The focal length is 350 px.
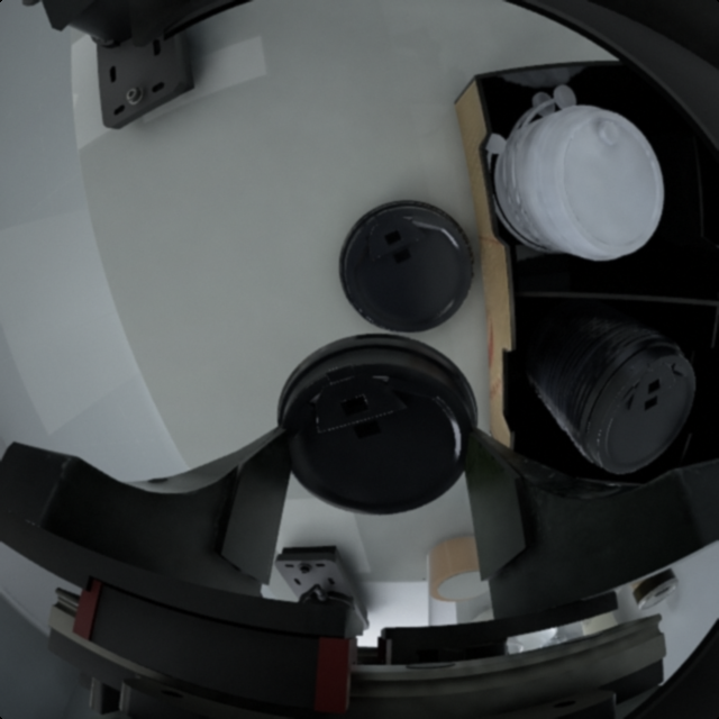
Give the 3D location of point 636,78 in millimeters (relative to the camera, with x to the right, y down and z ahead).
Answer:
(146, -149, 98)

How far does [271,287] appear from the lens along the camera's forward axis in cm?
23.6

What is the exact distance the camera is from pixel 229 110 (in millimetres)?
185

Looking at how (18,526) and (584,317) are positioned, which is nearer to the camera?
(18,526)

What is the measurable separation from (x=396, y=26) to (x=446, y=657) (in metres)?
0.313

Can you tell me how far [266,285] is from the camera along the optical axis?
235 mm

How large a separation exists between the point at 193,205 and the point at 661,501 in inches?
10.76

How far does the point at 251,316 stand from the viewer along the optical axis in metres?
0.245

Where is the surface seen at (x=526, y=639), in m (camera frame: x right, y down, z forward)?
(0.272, 0.457, 0.393)

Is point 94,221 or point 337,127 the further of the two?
point 94,221

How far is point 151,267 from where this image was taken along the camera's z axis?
0.231 m

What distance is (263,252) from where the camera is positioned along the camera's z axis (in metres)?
0.226

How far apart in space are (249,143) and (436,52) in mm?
141

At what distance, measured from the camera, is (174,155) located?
0.197 metres

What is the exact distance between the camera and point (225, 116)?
18.7cm

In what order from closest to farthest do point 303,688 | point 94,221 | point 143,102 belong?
point 303,688 → point 143,102 → point 94,221

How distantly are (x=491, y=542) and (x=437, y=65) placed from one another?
10.35 inches
